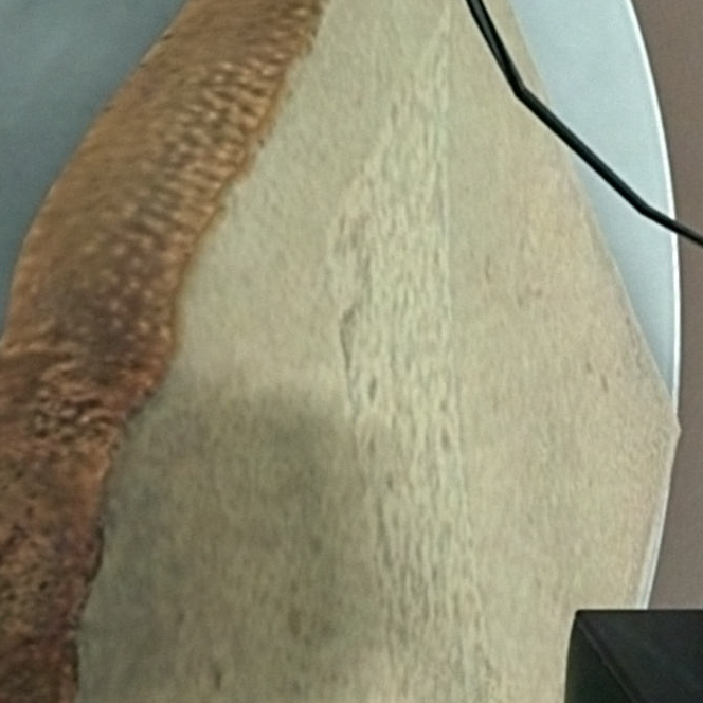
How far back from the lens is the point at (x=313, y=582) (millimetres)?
Around 137 millimetres

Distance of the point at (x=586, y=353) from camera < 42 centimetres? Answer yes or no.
Yes

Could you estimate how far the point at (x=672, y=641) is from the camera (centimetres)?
Around 11.4 centimetres

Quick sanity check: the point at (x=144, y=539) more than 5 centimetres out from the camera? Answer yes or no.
Yes

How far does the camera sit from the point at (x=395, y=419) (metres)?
Around 0.155 metres

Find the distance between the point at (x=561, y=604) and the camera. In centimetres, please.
Around 19.0 centimetres

